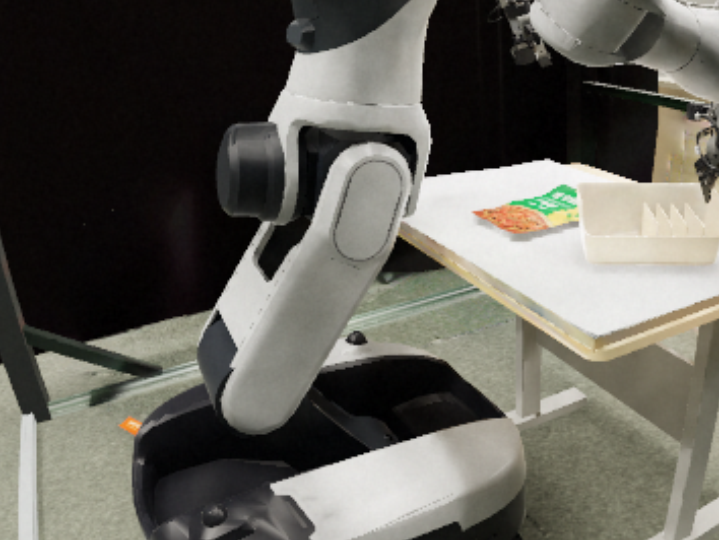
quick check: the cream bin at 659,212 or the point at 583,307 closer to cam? the point at 583,307
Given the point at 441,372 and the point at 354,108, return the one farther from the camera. the point at 441,372
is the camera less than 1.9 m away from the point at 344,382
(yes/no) yes
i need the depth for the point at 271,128 1.006 m
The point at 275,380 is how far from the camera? 1.043 m
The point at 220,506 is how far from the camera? 0.957 m
